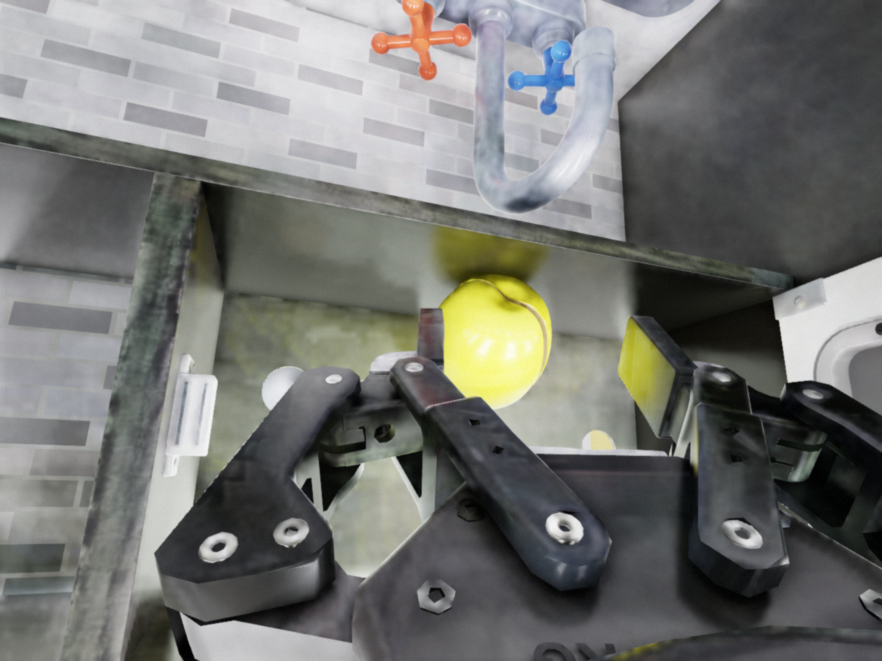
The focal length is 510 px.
How far should the end effector advance along its axis to be level with the point at 371,514 in cm? Along the tool axis, the point at 371,514 sits beyond the tool tip by 6 cm.
How far should the end effector advance along its axis to be level with the point at 340,525 in cm? Along the tool axis, the point at 340,525 sits beyond the tool tip by 5 cm.
How far should the end effector advance along its axis to be level with the point at 606,33 in cm? Along the tool axis, the point at 606,33 sits beyond the tool tip by 11 cm.
Side offset from my fingertips to the point at 340,525 in cm? To line the gripper up with the point at 340,525, it needs to move 9 cm left.
Tell me if the tool tip is pointed at the point at 606,33 with no more than 4.8 cm of miss. True or false? false
In this picture, the point at 371,514 is left of the gripper or right? Horizontally, the point at 371,514 is offset from the gripper to the left.
